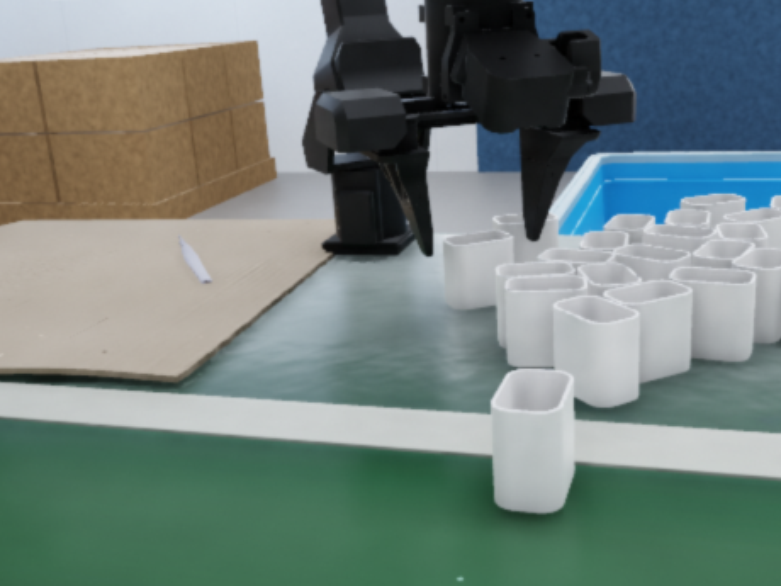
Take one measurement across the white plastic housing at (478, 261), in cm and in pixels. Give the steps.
Real size: about 5.0 cm
Edges: (477, 232), (481, 307)
Apparent size = sqrt((481 - 477)^2 + (307 - 232)^2) = 75 px
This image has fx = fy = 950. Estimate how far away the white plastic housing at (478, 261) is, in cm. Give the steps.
Distance = focal length * real size / apparent size = 950 * 5.0 / 75 = 63.3 cm
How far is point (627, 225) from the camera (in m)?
0.638
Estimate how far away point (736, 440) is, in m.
0.406
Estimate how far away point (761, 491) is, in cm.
36.8
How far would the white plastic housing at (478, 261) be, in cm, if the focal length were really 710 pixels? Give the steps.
Distance = focal length * real size / apparent size = 710 * 5.0 / 75 = 47.3 cm
